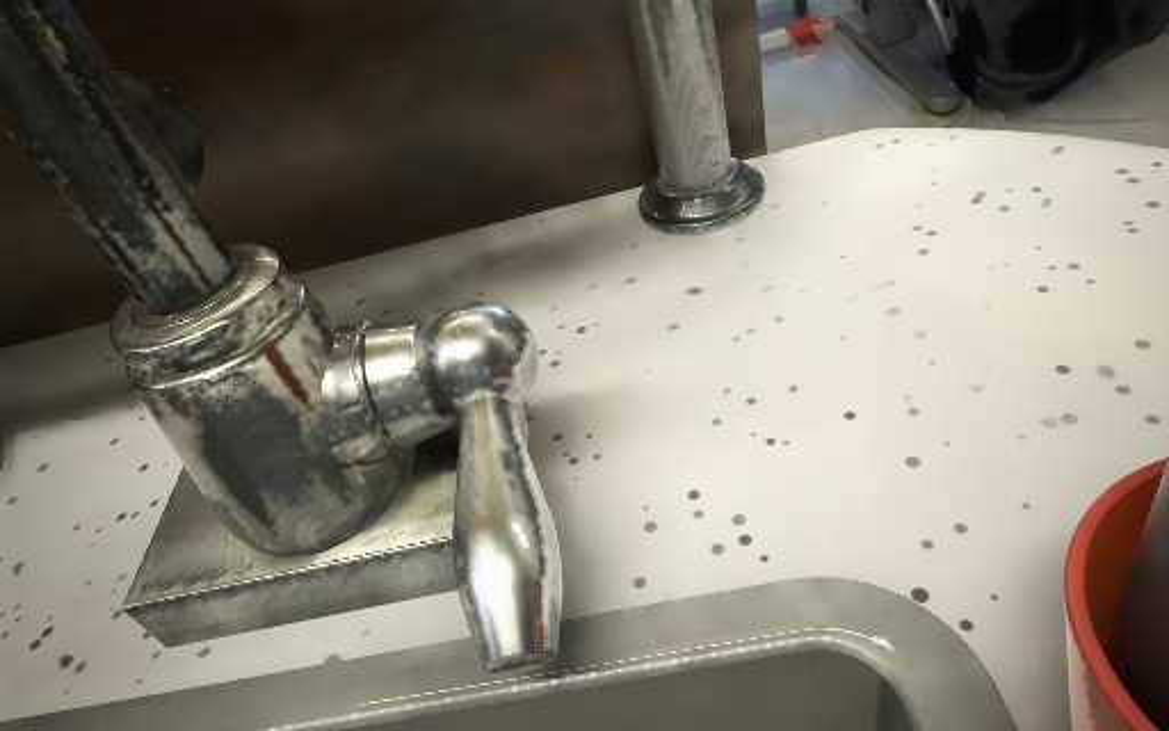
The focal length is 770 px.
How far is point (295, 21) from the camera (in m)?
0.25
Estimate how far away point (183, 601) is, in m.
0.17
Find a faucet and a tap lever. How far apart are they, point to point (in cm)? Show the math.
Faucet: pixel (122, 209), depth ≈ 12.8 cm
Tap lever: pixel (519, 633), depth ≈ 13.2 cm
Gap in the image plane ≈ 9.8 cm
Depth gap = 13.2 − 12.8 = 0.4 cm
Total distance = √(gap in the image plane² + depth gap²) = √(9.8² + 0.4²) = 9.8 cm
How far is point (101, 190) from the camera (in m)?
0.12
